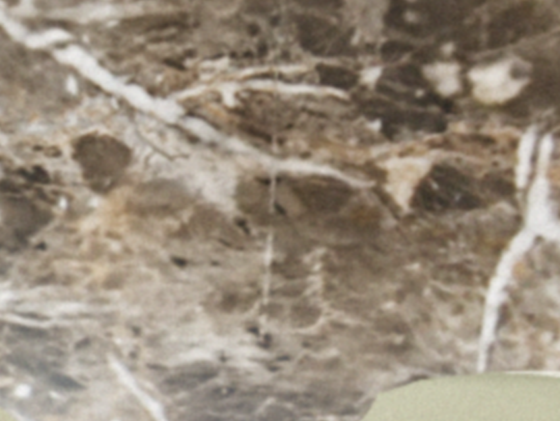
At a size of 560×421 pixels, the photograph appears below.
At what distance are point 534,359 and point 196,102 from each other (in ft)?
0.402

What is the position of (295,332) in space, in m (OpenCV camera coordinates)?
(0.004, 0.035, 0.222)

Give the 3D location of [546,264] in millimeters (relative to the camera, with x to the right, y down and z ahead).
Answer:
(75, 16, 230)

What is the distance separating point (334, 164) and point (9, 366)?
0.109 meters

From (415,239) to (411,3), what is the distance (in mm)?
65

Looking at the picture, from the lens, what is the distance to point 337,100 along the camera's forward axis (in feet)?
0.712

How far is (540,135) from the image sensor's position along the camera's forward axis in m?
0.226

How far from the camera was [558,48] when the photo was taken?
0.737ft

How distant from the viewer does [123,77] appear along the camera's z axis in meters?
0.208

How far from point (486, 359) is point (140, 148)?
11.7 centimetres

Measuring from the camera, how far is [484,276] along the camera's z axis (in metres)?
0.228

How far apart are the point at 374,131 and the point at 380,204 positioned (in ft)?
0.067

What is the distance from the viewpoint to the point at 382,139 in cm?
22.0

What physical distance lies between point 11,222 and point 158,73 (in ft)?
0.192

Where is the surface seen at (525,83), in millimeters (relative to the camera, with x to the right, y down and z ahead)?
(67, -35, 224)

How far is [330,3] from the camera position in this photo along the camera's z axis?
0.214 meters

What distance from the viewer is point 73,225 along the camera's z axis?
0.210 m

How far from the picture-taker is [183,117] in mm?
211
